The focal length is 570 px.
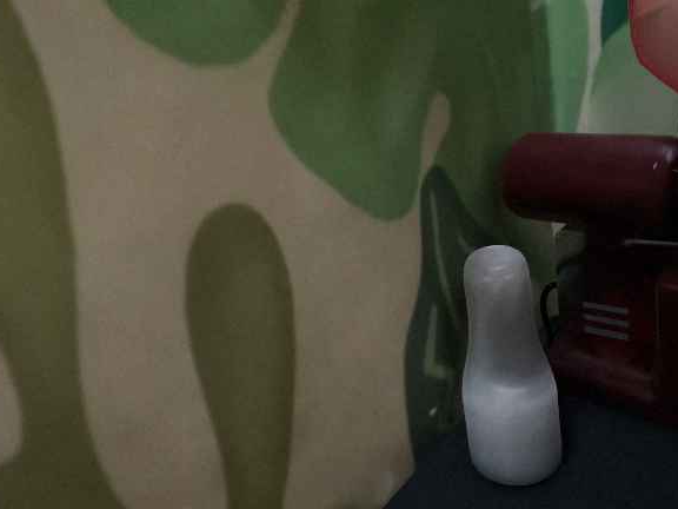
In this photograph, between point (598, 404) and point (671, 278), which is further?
point (598, 404)

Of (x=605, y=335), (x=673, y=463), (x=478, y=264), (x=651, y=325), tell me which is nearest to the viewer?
(x=478, y=264)

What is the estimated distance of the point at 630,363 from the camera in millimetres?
418

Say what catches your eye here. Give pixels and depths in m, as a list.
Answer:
- white bottle (509, 448): 0.371 m

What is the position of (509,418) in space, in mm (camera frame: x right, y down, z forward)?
(111, 106, 362)

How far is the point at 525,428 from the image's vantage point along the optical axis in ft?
1.19

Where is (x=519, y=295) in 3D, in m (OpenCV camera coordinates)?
(0.112, 0.025, 0.344)

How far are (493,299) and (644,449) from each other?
0.17m

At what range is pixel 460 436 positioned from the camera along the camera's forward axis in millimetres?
444

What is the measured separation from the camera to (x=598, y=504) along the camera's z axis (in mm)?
357

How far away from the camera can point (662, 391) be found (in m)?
0.39

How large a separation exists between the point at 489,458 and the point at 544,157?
22.1 centimetres

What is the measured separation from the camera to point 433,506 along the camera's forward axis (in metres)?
0.39

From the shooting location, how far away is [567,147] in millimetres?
407

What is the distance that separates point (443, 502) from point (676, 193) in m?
0.26

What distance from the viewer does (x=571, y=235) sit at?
421mm

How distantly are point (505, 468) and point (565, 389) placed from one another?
0.12 metres

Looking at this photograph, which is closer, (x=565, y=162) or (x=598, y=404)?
(x=565, y=162)
